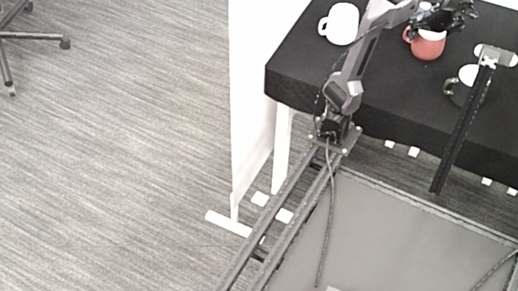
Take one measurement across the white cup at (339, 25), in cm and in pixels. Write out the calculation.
Real span ≈ 12.3 cm
Opposite edges: (331, 41), (350, 4)
Span in the image = √((350 − 331)² + (41 − 4)²) = 42 px
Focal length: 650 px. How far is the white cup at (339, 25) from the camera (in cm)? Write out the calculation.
Depth = focal length × real span ÷ span in the image = 650 × 12.3 ÷ 42 = 190.4 cm
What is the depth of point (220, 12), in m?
3.256
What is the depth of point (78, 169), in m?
2.708
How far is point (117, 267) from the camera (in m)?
2.430
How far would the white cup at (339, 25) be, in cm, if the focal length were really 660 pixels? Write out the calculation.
Depth = focal length × real span ÷ span in the image = 660 × 12.3 ÷ 42 = 193.3 cm
